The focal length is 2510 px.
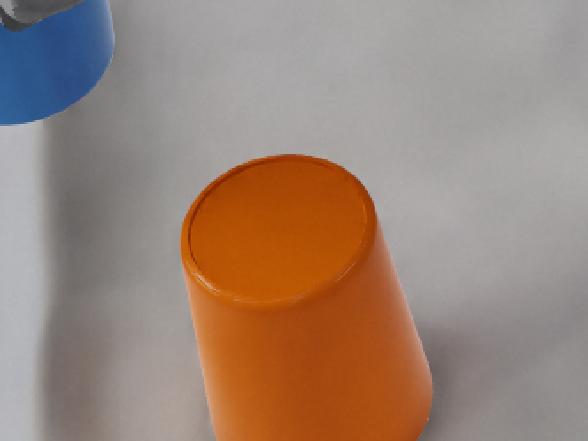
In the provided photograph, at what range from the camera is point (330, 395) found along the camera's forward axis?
0.670m

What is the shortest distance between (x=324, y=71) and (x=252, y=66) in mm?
24

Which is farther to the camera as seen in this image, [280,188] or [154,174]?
[154,174]

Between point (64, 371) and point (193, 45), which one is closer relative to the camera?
point (64, 371)

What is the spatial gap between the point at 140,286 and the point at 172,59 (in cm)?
9.3

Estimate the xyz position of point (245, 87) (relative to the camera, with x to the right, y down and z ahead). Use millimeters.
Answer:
(-16, -42, 802)

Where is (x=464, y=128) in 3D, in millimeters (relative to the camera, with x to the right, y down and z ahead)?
(53, -29, 778)

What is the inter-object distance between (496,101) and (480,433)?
0.409ft

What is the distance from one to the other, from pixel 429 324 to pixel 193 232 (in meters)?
0.099

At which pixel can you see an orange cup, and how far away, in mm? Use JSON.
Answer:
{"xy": [257, 245], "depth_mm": 658}

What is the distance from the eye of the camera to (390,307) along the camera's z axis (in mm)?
670

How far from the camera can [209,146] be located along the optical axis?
0.790 m

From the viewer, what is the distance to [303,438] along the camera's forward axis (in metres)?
0.681

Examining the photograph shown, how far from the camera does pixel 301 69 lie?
80.3 centimetres

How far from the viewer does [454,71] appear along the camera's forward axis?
0.793 metres

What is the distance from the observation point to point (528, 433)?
0.703 metres

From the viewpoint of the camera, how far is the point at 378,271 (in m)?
0.659

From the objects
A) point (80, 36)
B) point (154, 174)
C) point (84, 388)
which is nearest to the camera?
point (80, 36)
